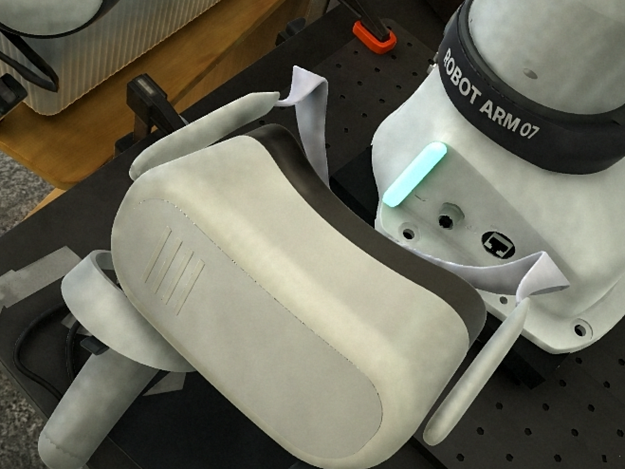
Is the headset at (340, 381) more distant from the camera than 40 cm? (yes/no) -> No.
Compute the depth of point (399, 121) in camera coordinates. (in cm) Leave out the unit. -> 53.8
Camera-to-point (271, 273) range, in cm? Leave out the unit. -> 29.7
Q: distance between the headset at (340, 381) and point (619, 134), in cm? Leave out the unit. -> 24.6
Give the depth of point (229, 252) relative to the camera. (in cm) Leave out the unit. -> 30.1
Please give distance of point (229, 252) from point (271, 273). (in cm) Leave out the unit. -> 2.0
Is point (450, 453) less than 120 cm from the camera? (yes/no) -> Yes.
Between point (573, 183) and point (618, 368), which is at greater depth? -> point (618, 368)
